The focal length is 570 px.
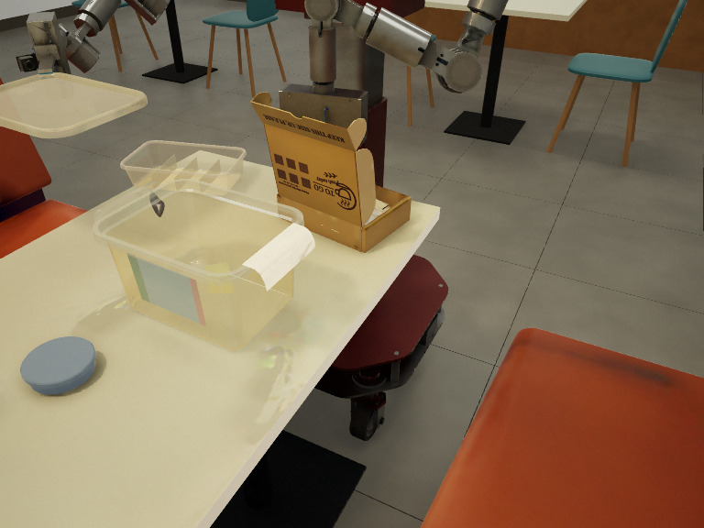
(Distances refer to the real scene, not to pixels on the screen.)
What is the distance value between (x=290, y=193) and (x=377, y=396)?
2.238 feet

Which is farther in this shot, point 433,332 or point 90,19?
point 433,332

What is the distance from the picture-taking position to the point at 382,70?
50.00 inches

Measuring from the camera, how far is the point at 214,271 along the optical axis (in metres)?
0.705

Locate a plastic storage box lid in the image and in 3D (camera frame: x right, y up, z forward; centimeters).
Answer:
(33, 99), at (-51.5, 26.6, 92.2)

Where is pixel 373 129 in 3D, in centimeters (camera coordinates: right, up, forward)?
(4.9, 30.5, 129.2)

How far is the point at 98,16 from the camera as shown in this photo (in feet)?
4.227

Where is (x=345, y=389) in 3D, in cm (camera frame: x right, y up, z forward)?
(-1.7, -31.1, 141.5)

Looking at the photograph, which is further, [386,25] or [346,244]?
[346,244]

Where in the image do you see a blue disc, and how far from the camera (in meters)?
(70, 358), 0.728 meters

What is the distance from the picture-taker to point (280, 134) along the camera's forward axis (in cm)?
93.7

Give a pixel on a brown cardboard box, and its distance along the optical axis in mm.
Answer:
(317, 177), 946 mm

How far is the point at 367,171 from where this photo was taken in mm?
902

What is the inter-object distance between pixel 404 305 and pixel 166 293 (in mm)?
870

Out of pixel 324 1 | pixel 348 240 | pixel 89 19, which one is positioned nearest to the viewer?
pixel 324 1

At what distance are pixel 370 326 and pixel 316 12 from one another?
81.4 cm

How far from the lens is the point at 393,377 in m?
1.423

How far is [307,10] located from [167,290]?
0.476 metres

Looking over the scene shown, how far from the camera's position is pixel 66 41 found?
1204mm

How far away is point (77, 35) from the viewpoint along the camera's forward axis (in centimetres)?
125.9
